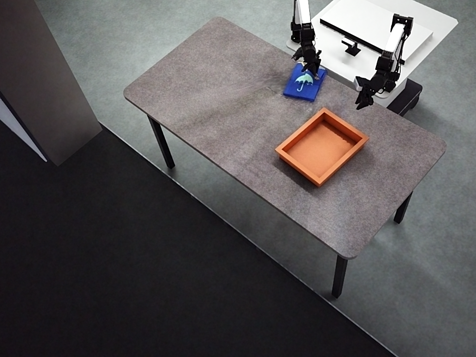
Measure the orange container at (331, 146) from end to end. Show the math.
Physical size: about 34.2 cm
Edge pixels: (295, 169), (346, 122)
Size in the image = sqrt((346 - 295)^2 + (169 - 122)^2) = 69 px
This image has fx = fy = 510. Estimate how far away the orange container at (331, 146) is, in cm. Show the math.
Depth = focal length * physical size / size in the image = 510 * 34.2 / 69 = 252.8 cm
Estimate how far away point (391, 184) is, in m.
2.32
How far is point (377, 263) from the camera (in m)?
2.91
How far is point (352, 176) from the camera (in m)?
2.36
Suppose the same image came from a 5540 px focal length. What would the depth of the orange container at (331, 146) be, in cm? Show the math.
Depth = focal length * physical size / size in the image = 5540 * 34.2 / 69 = 2745.9 cm
